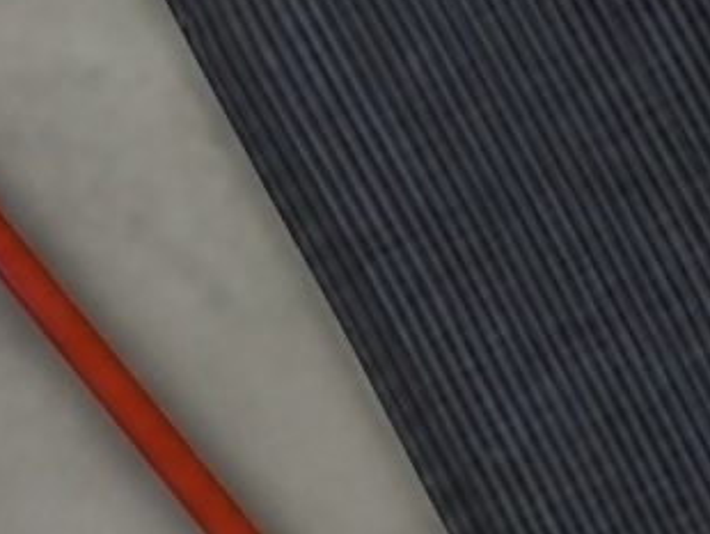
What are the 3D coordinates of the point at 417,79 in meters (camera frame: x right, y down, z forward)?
(0.012, -0.037, 1.156)

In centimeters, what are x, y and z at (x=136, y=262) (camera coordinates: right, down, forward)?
(-4.3, -0.1, 115.4)

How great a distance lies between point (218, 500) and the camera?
1.137 m

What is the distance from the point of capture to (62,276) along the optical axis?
1155mm

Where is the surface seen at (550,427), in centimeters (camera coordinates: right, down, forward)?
(3.8, 3.1, 114.2)

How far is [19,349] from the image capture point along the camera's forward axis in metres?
1.152

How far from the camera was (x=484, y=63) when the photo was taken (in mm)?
1156

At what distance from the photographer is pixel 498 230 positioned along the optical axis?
115.0cm

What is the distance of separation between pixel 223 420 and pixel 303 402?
0.016 m

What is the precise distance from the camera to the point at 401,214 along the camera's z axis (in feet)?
3.776

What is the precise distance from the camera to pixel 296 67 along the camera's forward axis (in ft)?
3.797

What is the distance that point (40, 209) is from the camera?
115.7 centimetres

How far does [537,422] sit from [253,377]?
0.184ft

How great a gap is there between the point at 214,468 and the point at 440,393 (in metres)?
0.046

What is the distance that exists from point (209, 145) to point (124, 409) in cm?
5.6

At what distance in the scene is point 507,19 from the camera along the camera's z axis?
115.7cm
